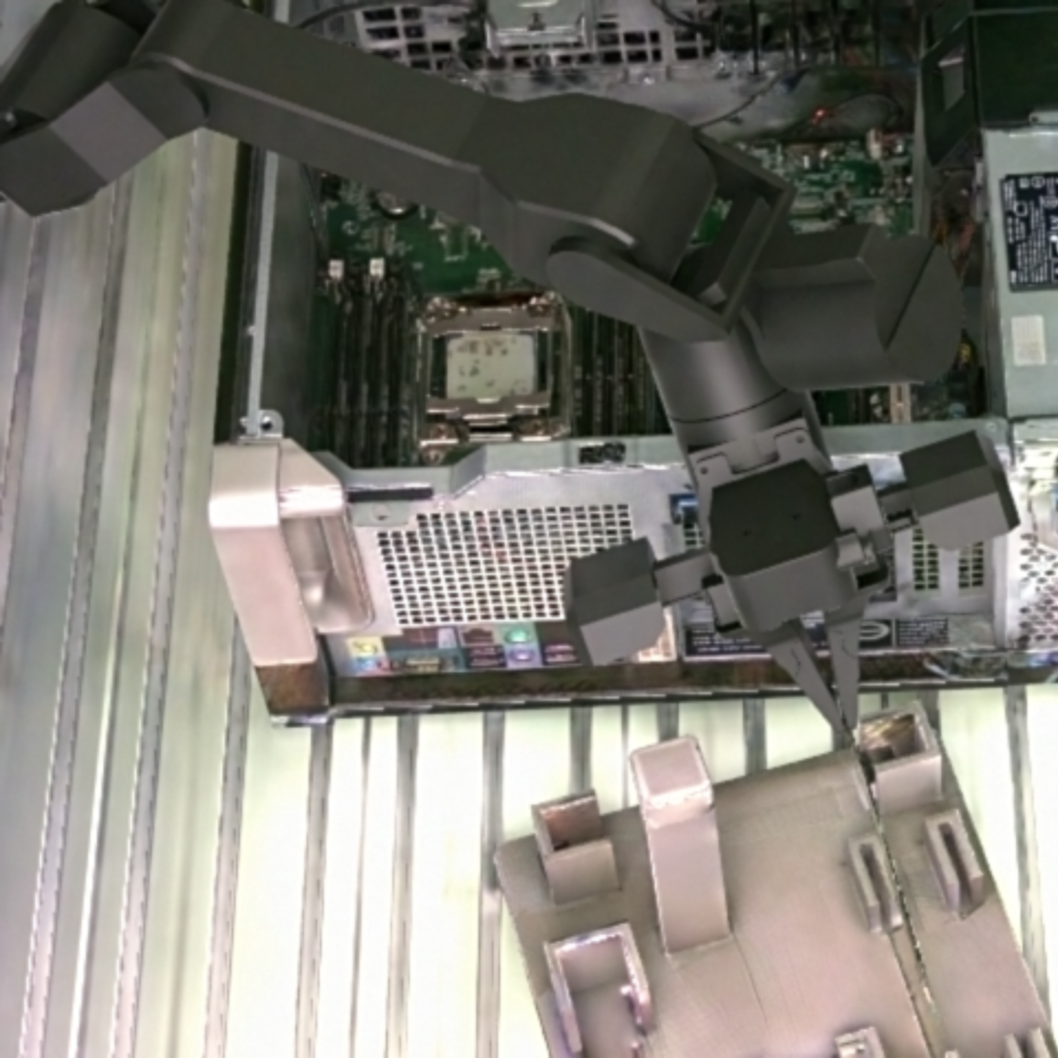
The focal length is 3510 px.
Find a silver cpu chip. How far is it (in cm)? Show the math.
Pixel: (516, 371)
Edges: (445, 365), (537, 365)
Size in pixels = 537 - 445 = 92 px
True size ≈ 4.5 cm
Distance from the camera = focal length × true size / size in pixels = 3510 × 4.5 / 92 = 171.7 cm
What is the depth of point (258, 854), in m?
1.590
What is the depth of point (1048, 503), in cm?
149.8
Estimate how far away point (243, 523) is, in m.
1.488
